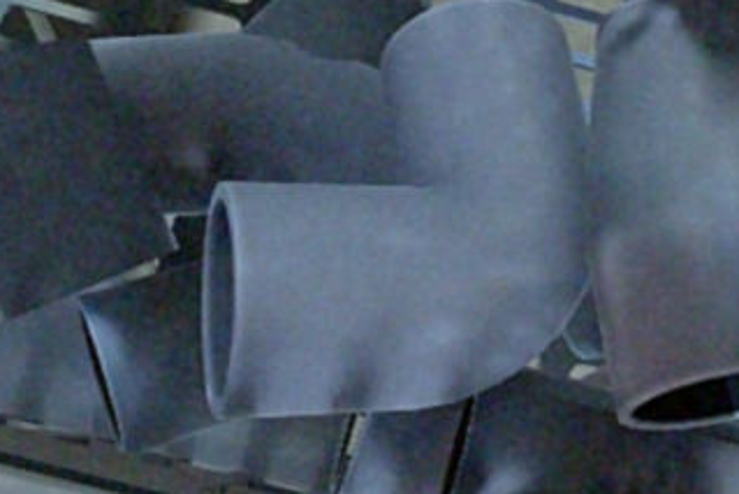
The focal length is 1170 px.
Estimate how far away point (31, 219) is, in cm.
25.6
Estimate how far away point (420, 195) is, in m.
0.240
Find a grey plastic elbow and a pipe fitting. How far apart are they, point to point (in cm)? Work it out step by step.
Grey plastic elbow: at (350, 318), depth ≈ 22.0 cm
Pipe fitting: at (677, 156), depth ≈ 23.9 cm
Offset in the image plane ≈ 7.1 cm
Depth offset = 23.9 - 22.0 = 1.9 cm
Distance = sqrt(offset in the image plane^2 + depth offset^2) = sqrt(7.1^2 + 1.9^2) = 7.3 cm
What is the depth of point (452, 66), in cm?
26.3
